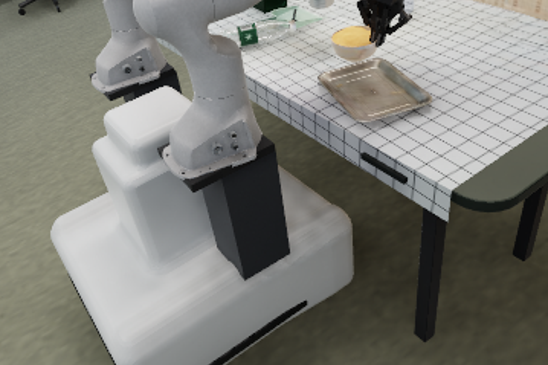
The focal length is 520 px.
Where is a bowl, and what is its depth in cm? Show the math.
Position in the image: (342, 43)
Opposite edges: (331, 44), (375, 44)
Size in pixels = 375 - 331 = 44 px
Physical size ≈ 10.1 cm
Depth = focal length * physical size / size in pixels = 520 * 10.1 / 44 = 119.4 cm
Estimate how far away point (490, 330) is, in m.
1.47
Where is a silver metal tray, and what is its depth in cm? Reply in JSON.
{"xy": [391, 92], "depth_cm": 120.9}
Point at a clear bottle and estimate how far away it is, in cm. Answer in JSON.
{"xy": [264, 34], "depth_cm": 150.8}
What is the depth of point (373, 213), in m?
1.91
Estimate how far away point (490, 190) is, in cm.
91.2
